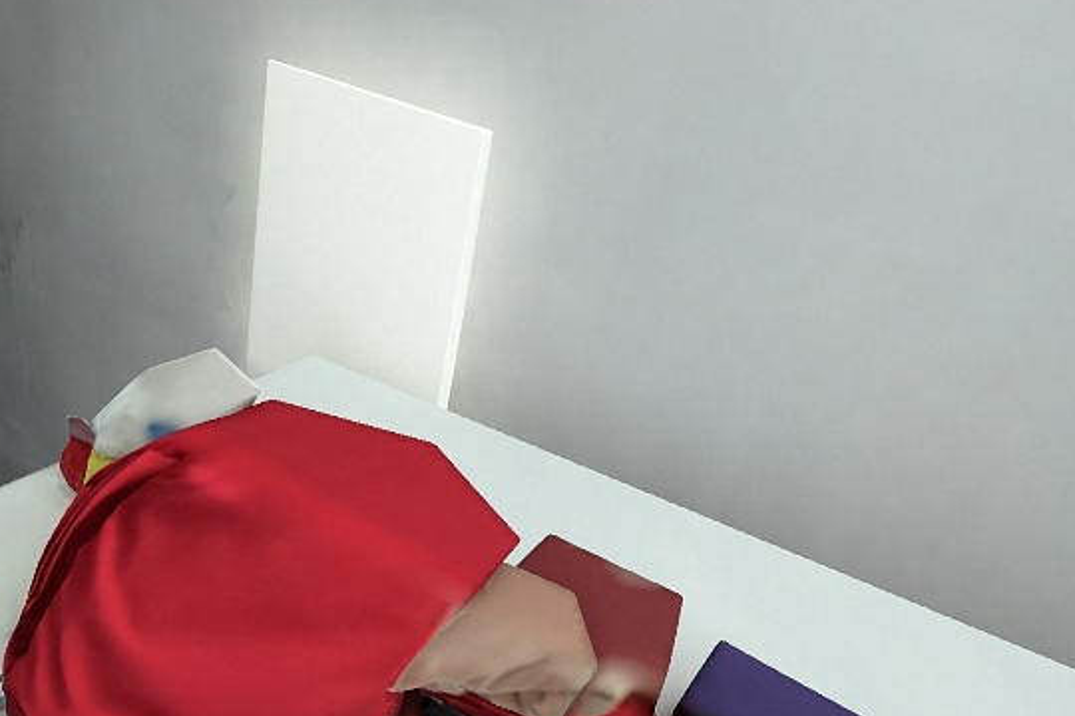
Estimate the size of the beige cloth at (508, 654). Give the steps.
True size ≈ 9.0 cm
Edges: (470, 707), (559, 586)
Size in pixels = √((559 - 470)² + (707 - 586)²) = 150 px
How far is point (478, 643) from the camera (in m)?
0.443
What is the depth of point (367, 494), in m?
0.501
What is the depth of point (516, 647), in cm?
44.8
